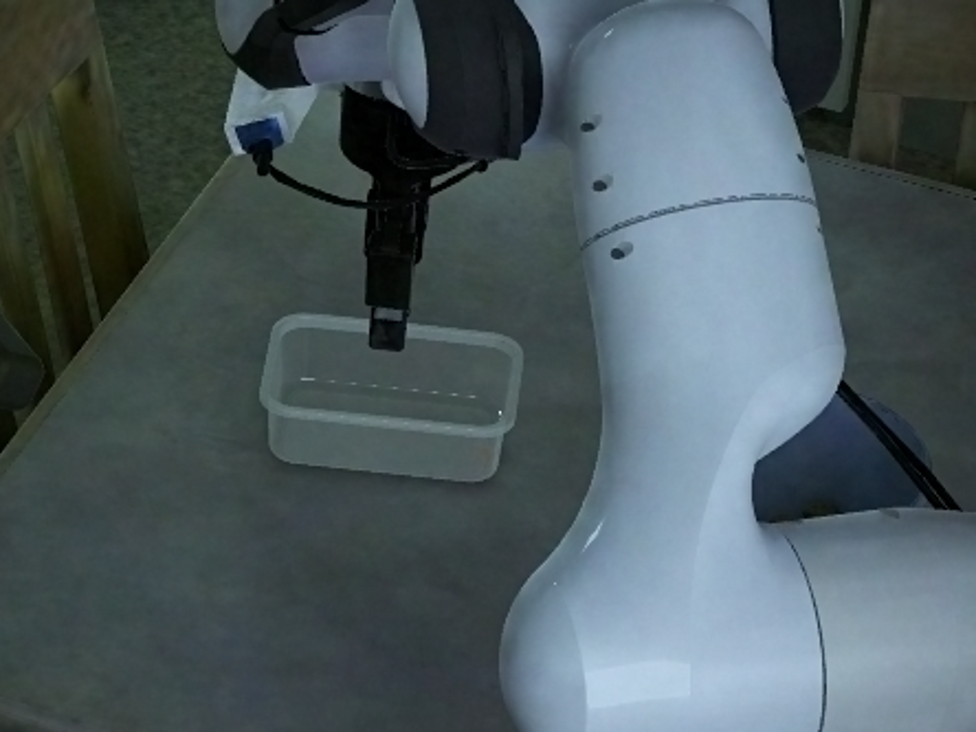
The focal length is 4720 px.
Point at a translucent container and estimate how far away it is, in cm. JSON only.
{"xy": [464, 383], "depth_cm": 288.9}
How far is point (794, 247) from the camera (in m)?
2.121
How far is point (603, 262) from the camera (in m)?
2.137
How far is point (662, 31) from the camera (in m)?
2.139
